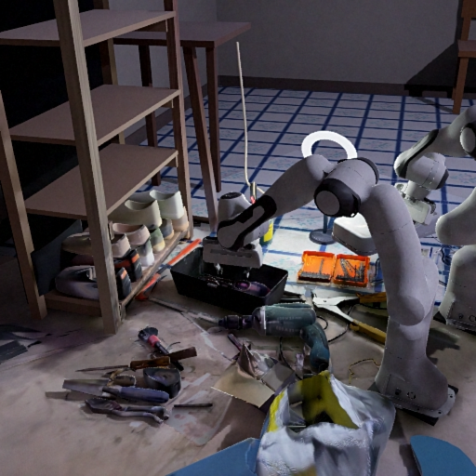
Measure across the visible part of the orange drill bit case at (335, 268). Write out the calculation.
Physical size ≈ 25.1 cm
Opposite edges: (304, 264), (367, 272)
Size in the image = √((367 − 304)² + (272 − 264)²) = 64 px
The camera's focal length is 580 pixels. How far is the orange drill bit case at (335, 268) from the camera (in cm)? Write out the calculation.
Distance from the camera = focal length × physical size ÷ size in the image = 580 × 25.1 ÷ 64 = 227.5 cm
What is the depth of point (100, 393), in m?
1.669
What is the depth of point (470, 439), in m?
1.527
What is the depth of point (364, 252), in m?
2.100
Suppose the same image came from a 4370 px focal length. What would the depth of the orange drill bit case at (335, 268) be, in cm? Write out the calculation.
Distance from the camera = focal length × physical size ÷ size in the image = 4370 × 25.1 ÷ 64 = 1713.9 cm
